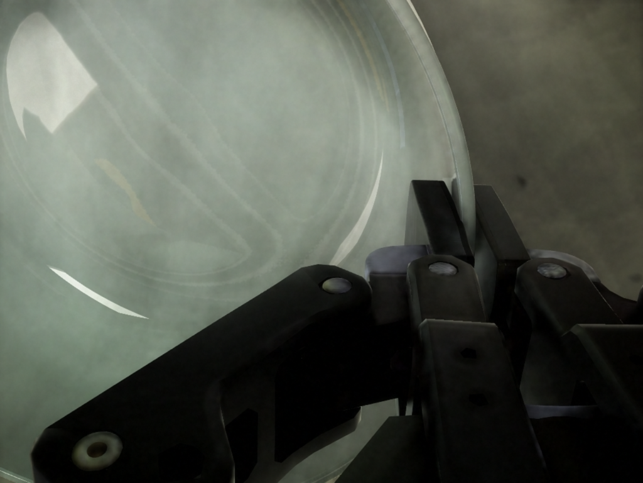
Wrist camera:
Tell me: the surface at (153, 463) or the surface at (291, 202), which is nearer the camera?
=> I'd say the surface at (153, 463).
For my depth test, please say which of the surface at (387, 301) and the surface at (387, 178) is the farther object.
=> The surface at (387, 178), it's more distant.
From where the camera stands, is the surface at (90, 427) or the surface at (281, 172) closer?
=> I'd say the surface at (90, 427).
